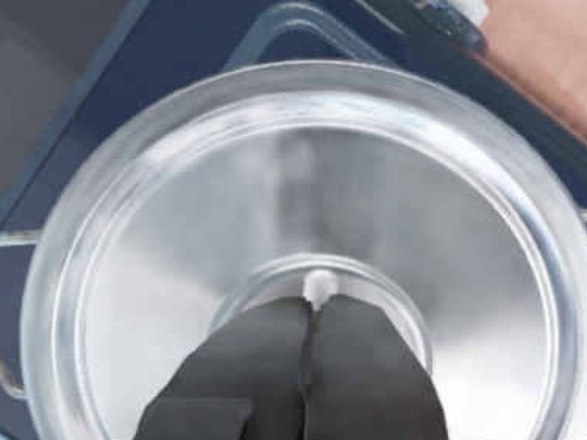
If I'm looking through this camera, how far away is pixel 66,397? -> 5 inches or so.
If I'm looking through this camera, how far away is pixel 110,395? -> 5 inches or so.
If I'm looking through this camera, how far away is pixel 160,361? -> 5 inches or so.
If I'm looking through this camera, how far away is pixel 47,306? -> 5 inches or so.
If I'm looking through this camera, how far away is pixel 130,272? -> 5 inches or so.
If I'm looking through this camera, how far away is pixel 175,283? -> 5 inches or so.
